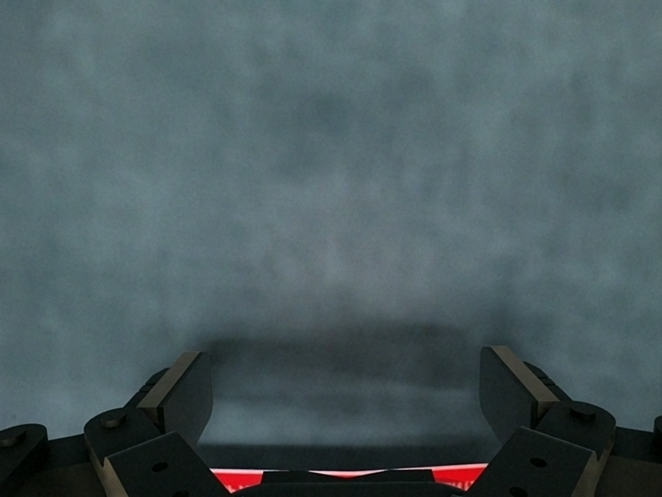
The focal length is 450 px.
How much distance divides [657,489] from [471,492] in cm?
4.9

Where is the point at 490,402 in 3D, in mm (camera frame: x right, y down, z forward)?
(47, 45, 132)

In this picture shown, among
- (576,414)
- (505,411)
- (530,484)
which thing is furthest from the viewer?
(505,411)

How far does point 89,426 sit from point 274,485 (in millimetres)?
46

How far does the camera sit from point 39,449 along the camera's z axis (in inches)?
3.56

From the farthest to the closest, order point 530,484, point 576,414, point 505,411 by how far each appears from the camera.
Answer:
1. point 505,411
2. point 576,414
3. point 530,484

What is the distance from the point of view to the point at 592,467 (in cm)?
7.6

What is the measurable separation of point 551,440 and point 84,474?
0.091 meters

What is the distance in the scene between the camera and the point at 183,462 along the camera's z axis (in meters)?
0.075

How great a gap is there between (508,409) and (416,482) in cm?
5.1

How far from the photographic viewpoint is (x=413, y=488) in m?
0.076

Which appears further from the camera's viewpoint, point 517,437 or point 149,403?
point 149,403

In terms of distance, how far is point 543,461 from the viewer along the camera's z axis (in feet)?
0.239

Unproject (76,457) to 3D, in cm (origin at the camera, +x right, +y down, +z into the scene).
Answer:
(-5.3, 4.3, 9.3)

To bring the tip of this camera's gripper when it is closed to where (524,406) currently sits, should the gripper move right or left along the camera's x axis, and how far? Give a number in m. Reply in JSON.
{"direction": "right", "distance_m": 0.042}

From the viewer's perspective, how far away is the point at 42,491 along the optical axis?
90 mm

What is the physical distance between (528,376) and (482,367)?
0.080 ft

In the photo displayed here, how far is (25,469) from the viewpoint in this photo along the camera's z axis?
8.5cm

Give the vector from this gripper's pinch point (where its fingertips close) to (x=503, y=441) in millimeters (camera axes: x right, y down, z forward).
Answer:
(42, 12, -26)

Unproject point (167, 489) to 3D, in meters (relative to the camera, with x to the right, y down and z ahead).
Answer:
(-0.025, 0.037, 0.068)

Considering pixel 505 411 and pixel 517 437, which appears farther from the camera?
pixel 505 411

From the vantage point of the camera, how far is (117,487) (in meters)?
0.073

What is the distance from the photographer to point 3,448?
0.088m

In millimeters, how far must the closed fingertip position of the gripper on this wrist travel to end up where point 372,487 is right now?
72

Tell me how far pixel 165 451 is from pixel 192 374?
0.161 ft

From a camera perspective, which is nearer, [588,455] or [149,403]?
[588,455]
